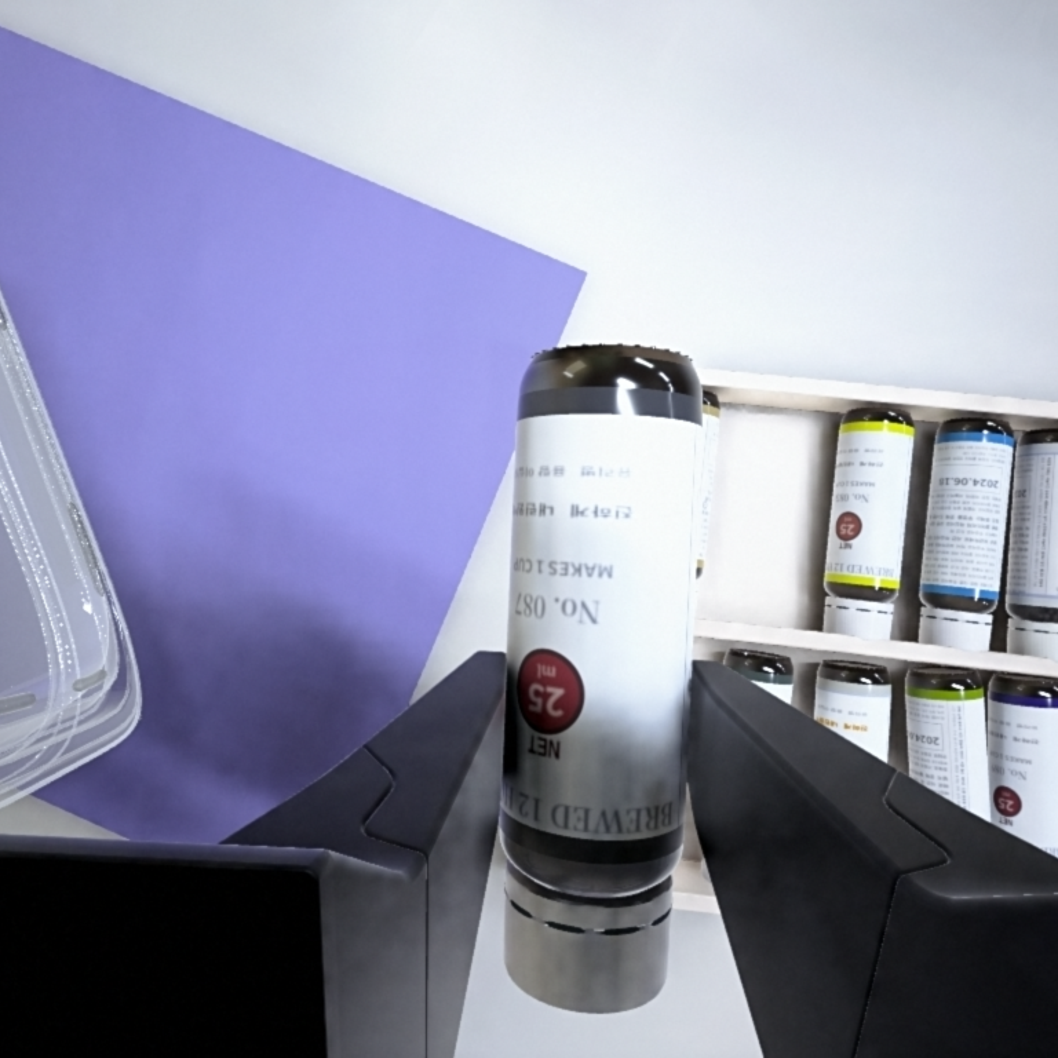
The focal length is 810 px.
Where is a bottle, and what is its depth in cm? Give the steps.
Position in the image: (566, 621)
Endpoints: (588, 896), (612, 344)
Apparent size = √((612 − 588)² + (896 − 344)²) = 553 px
True size ≈ 6.4 cm
Distance = focal length × true size / apparent size = 810 × 6.4 / 553 = 9.4 cm
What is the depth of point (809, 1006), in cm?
7.1
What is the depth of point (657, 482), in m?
0.095
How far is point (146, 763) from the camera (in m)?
0.303
